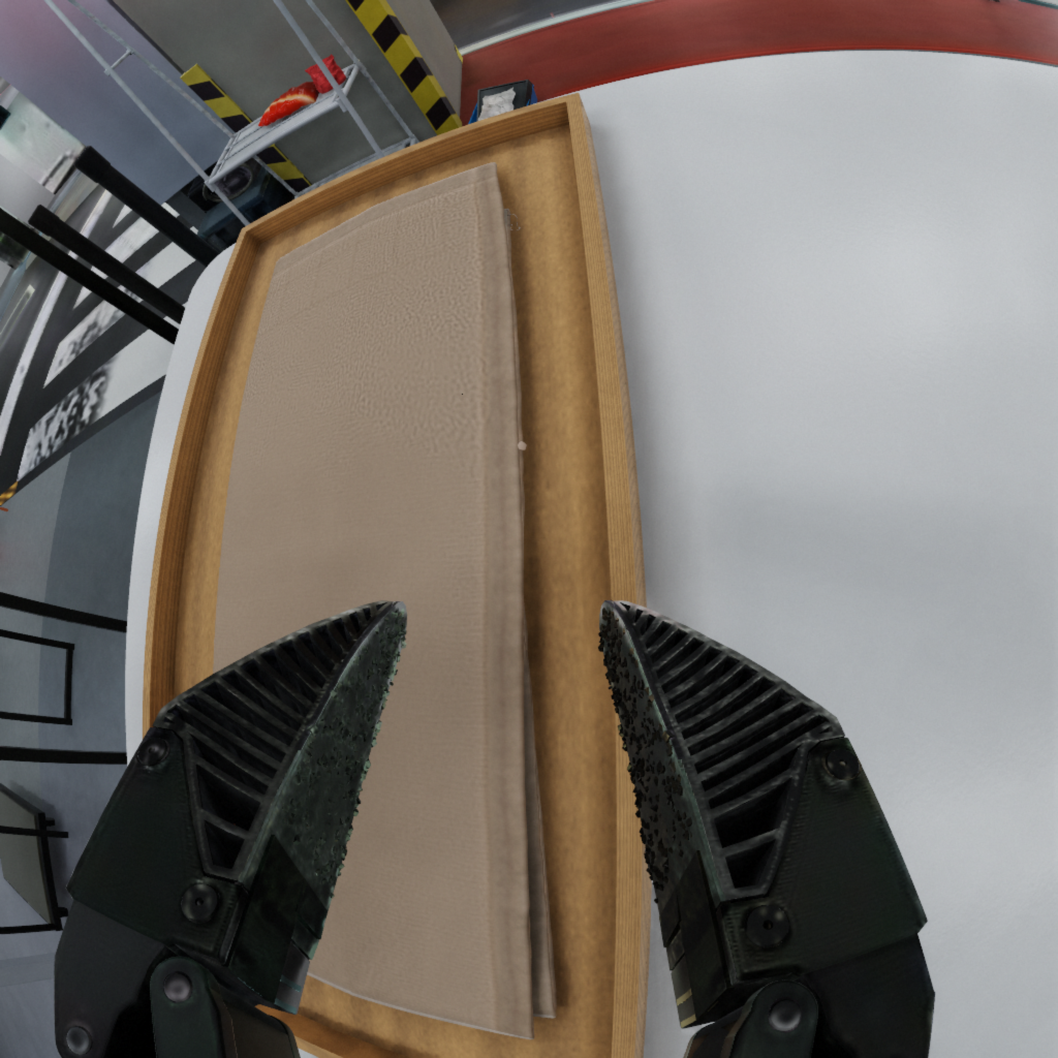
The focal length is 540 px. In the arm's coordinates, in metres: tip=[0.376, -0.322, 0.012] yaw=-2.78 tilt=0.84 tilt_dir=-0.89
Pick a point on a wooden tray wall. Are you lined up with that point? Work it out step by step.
Wooden tray wall: pixel (627, 559)
Spot straight below the gripper: (588, 637)
Gap right in the image ~ 0.017 m
Gap up in the image ~ 0.022 m
Image right, in the arm's axes = (cos(yaw), sin(yaw)) = (cos(-2.78), sin(-2.78)) = (-0.935, -0.354)
Image up, in the arm's axes = (-sin(yaw), cos(yaw)) = (0.354, -0.935)
Move = gap right * image right + gap up * image up = 0.017 * (-0.935, -0.354) + 0.022 * (0.354, -0.935) = (-0.008, -0.027) m
Goal = tip + move = (0.376, -0.322) + (-0.008, -0.027) = (0.368, -0.349) m
Distance to move = sqrt((-0.008)**2 + (-0.027)**2) = 0.028 m
Lined up (within 0.02 m)? 0.028 >= 0.02, so no
